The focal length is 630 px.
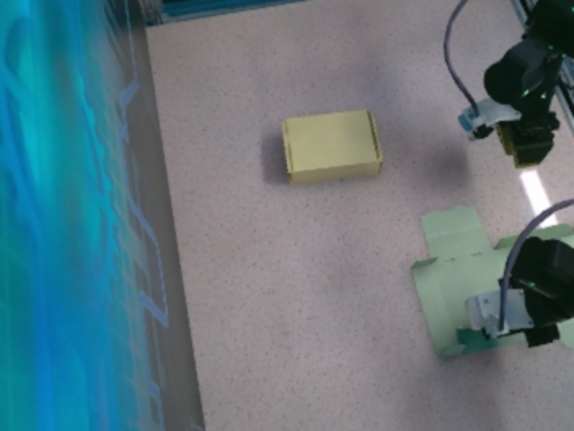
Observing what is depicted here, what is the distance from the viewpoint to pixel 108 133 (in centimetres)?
70.6

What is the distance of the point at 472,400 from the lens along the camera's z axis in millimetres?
892

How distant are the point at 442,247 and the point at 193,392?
0.439 m

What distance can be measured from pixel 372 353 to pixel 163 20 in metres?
0.760

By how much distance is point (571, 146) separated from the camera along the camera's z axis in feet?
3.473

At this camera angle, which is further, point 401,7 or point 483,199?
point 401,7

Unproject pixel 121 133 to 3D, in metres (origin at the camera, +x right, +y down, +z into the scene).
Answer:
(-0.200, -0.100, 0.777)

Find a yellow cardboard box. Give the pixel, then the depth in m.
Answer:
(354, 151), 1.024 m

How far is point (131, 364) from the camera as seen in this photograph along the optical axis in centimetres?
59.1

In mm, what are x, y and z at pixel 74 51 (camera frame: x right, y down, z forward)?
(-208, -161, 633)

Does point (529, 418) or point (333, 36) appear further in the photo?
point (333, 36)

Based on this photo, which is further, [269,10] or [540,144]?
[269,10]

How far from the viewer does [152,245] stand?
0.818 metres

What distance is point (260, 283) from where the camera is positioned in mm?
980

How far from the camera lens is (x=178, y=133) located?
1100mm

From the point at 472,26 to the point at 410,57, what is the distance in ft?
0.471

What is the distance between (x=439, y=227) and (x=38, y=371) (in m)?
0.739

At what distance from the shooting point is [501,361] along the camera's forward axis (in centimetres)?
91.2
